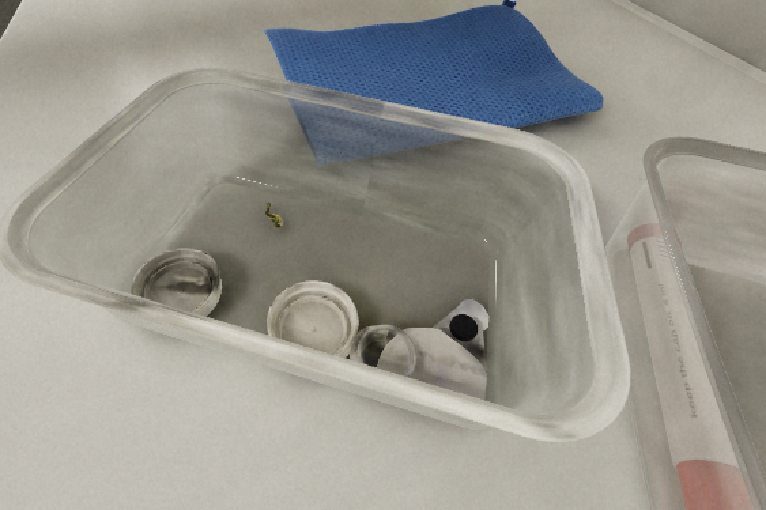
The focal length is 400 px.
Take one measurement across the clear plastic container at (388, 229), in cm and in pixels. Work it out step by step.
True size ~ 17.7 cm
Opposite edges: (74, 148), (620, 318)
Apparent size = sqrt((620 - 74)**2 + (318 - 148)**2) = 572 px
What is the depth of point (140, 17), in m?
0.328
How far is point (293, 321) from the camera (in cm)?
15.2
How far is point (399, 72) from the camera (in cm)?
25.5
